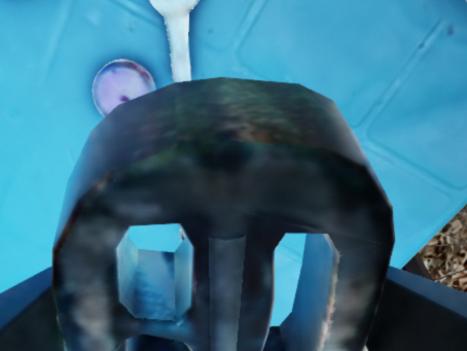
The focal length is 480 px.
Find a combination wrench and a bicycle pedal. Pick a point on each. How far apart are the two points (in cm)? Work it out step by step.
Combination wrench: at (177, 1), depth: about 26.1 cm
Bicycle pedal: at (119, 339), depth: about 9.6 cm
Offset in the image plane: about 15.0 cm
Depth offset = 26.1 - 9.6 = 16.5 cm
Straight-line distance = sqrt(offset in the image plane^2 + depth offset^2) = sqrt(15.0^2 + 16.5^2) = 22.3 cm
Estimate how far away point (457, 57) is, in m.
0.27
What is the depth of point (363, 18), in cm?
26.5
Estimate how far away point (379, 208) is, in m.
0.07
